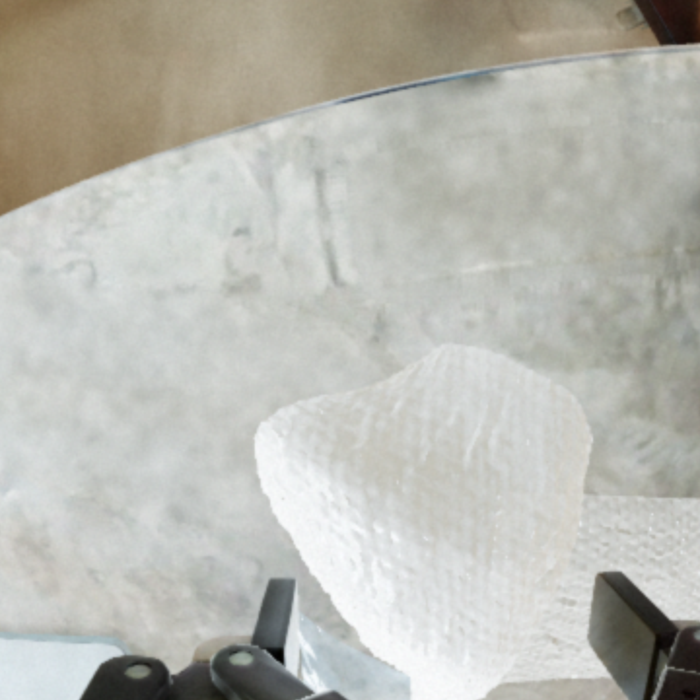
**Question:** Does the spot at <228, 175> or the bubble wrap @ <378, 508> sit farther from the camera?
A: the spot at <228, 175> B: the bubble wrap @ <378, 508>
**Answer:** A

**Question:** In this picture, how far from the camera is the spot at <401, 144>?
A: 32.4cm B: 17.3cm C: 60.6cm D: 113.4cm
**Answer:** B

**Question:** At what distance from the camera does the spot at <590, 341> appear?
A: 18.9cm B: 26.7cm C: 37.7cm
**Answer:** A

**Question:** How much larger is the depth of the spot at <35, 84> than that of the spot at <0, 389>?
A: 47.6cm B: 11.8cm C: 95.8cm D: 23.7cm
**Answer:** A

**Question:** How far away does the spot at <210, 39> sit from the point where this was shot?
A: 40.5cm B: 66.2cm
**Answer:** B

